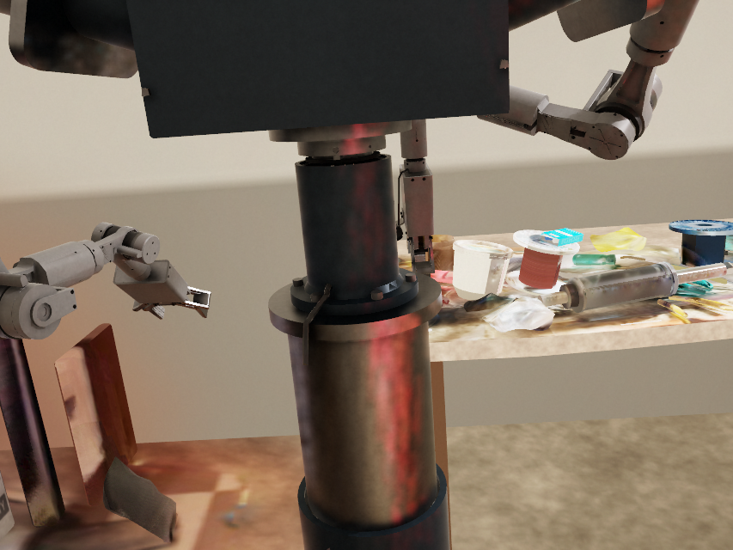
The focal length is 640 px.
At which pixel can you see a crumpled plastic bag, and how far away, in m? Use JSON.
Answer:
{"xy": [511, 312], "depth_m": 1.032}

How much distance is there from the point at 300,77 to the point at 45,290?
0.414m

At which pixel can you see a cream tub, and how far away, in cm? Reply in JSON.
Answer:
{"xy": [481, 274], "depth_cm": 120.8}

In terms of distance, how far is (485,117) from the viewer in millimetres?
901

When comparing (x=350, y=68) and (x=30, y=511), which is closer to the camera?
(x=350, y=68)

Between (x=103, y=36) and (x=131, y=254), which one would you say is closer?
(x=103, y=36)

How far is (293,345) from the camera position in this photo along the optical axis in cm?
57.9

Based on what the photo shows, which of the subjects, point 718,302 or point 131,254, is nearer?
point 131,254

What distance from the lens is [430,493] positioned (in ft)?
2.048

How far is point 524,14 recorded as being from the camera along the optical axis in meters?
0.492

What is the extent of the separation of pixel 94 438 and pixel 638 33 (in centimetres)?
192.7

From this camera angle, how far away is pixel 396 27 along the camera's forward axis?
0.451 m

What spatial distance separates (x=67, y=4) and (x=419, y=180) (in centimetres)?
52.8

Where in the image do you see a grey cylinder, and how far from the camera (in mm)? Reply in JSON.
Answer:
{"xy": [592, 295], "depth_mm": 1098}

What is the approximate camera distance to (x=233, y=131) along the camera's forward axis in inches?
19.03

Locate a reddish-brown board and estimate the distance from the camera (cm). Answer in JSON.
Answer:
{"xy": [106, 411], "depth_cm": 211.6}

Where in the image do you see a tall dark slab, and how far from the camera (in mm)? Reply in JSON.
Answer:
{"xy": [7, 375], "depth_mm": 1808}

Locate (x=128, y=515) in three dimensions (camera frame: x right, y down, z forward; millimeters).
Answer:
(-640, 646, 1725)

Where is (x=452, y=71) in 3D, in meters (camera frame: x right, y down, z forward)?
(0.062, -0.146, 0.456)

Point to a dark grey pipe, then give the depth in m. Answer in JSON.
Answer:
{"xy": [156, 518], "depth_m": 1.799}

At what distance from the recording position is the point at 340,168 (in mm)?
523

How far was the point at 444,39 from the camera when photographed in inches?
17.73

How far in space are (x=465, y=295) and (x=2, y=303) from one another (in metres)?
0.804
